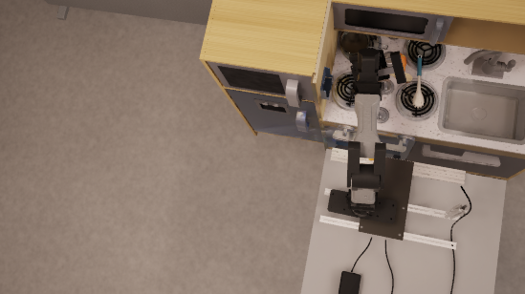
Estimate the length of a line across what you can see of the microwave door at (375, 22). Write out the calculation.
Actual span ~ 30.9 cm
Endpoints: (333, 17), (447, 31)
Span in pixels = sqrt((447 - 333)**2 + (31 - 17)**2) = 115 px
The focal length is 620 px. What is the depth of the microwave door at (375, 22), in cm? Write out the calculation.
Distance = focal length * actual span / span in pixels = 620 * 30.9 / 115 = 166.6 cm
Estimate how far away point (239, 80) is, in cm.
181.9
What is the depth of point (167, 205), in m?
2.677
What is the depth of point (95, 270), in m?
2.665
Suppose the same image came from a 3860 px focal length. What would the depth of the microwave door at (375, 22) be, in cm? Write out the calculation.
Distance = focal length * actual span / span in pixels = 3860 * 30.9 / 115 = 1037.2 cm
